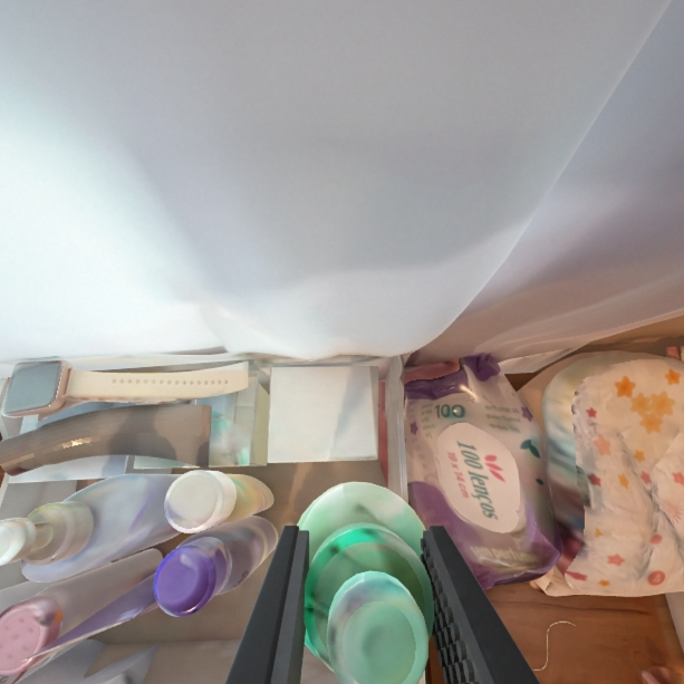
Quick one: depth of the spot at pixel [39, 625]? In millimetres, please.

200 millimetres

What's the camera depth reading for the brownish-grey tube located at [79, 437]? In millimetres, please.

263 millimetres

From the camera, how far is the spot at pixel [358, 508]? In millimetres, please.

117 millimetres

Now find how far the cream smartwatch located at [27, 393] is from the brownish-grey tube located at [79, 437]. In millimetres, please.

47 millimetres

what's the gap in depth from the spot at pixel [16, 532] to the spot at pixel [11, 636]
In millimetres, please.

31 millimetres

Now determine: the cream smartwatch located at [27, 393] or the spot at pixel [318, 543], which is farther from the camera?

The cream smartwatch located at [27, 393]

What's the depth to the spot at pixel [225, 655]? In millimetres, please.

290 millimetres

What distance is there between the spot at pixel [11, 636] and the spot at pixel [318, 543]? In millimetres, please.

222 millimetres

